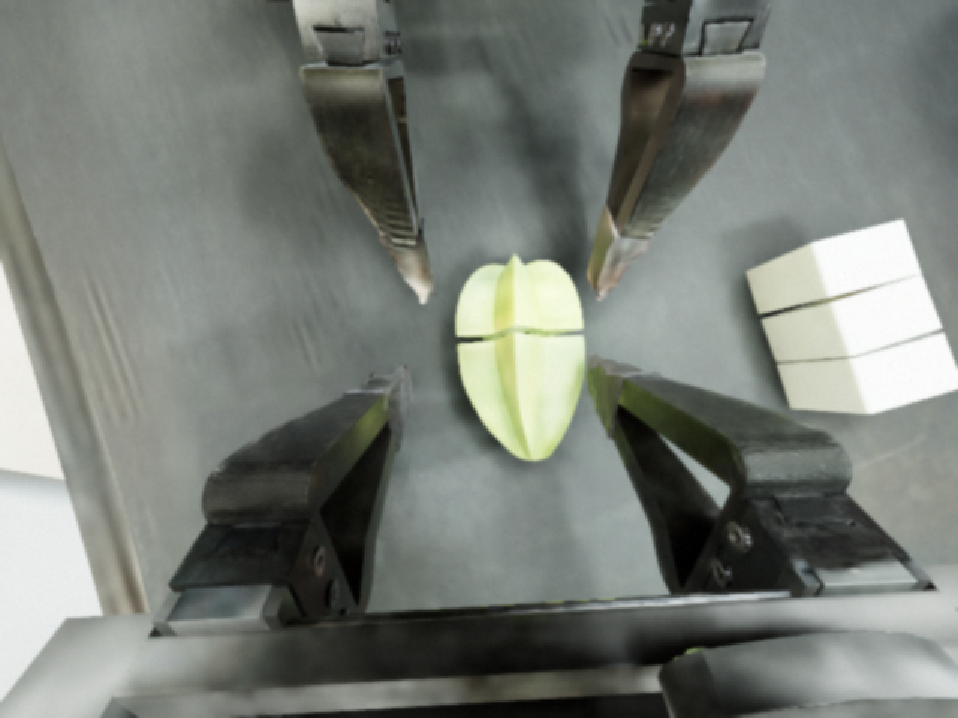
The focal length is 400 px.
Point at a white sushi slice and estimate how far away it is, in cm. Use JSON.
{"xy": [882, 388], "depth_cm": 14.4}
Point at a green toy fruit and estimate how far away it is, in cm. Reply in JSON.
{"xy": [532, 371], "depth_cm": 14.3}
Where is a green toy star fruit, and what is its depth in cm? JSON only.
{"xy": [523, 302], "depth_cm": 14.2}
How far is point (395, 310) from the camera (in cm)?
18.1
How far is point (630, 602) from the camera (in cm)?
6.3
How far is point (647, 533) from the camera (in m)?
0.18
